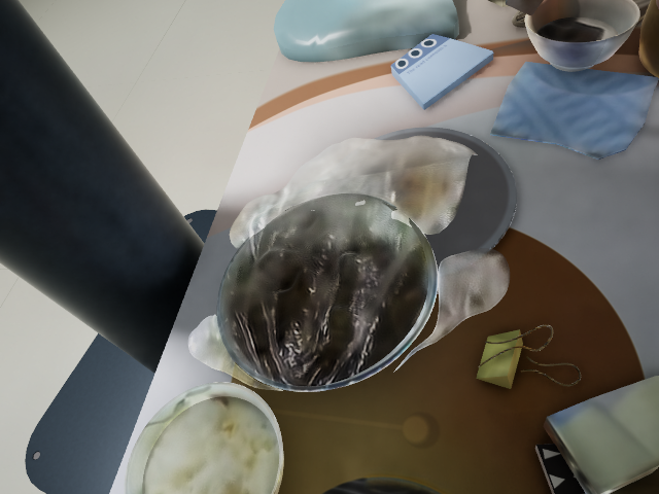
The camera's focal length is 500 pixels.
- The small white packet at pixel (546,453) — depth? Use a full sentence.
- The distance from the camera to the small white packet at pixel (546,453) is 33.1 centimeters.
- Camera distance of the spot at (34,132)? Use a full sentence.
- Seen from the camera, the spot at (34,132) lies at a depth of 35.1 centimeters.
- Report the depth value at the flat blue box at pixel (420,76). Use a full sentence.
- The z-distance from the camera to the flat blue box at pixel (420,76) is 57.6 centimeters.
